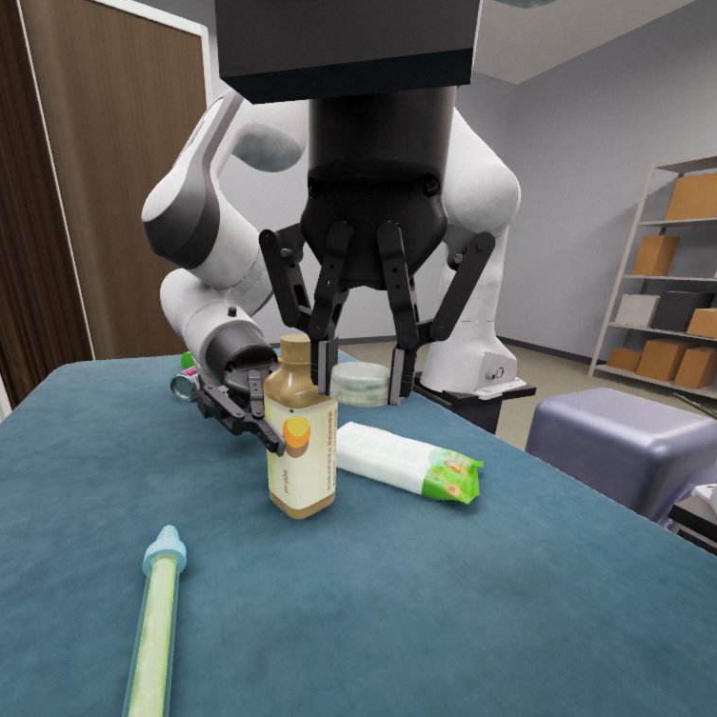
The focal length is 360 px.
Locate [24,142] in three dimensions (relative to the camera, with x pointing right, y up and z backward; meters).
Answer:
(-0.981, 0.616, -1.061)

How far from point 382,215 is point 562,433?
22.69 inches

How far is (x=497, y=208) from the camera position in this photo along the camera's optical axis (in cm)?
58.1

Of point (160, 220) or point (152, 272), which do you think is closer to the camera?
point (160, 220)

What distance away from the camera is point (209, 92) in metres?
1.439

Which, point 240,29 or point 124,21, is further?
point 124,21

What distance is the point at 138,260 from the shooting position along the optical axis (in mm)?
1392

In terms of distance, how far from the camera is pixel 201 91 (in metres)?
1.424

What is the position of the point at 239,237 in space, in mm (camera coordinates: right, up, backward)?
(-144, 137, -437)

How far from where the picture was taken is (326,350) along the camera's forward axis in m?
0.230

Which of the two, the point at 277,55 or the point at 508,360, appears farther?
the point at 508,360

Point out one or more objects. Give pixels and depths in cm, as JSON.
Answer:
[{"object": "drink bottle", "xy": [302, 426], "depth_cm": 31.5}]

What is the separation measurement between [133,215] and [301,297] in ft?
4.775

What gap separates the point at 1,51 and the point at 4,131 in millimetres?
216

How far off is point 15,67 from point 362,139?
150.7cm

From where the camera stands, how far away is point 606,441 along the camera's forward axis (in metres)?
0.567

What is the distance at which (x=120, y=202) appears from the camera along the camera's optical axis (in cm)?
132.7

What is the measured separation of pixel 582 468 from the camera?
0.598m
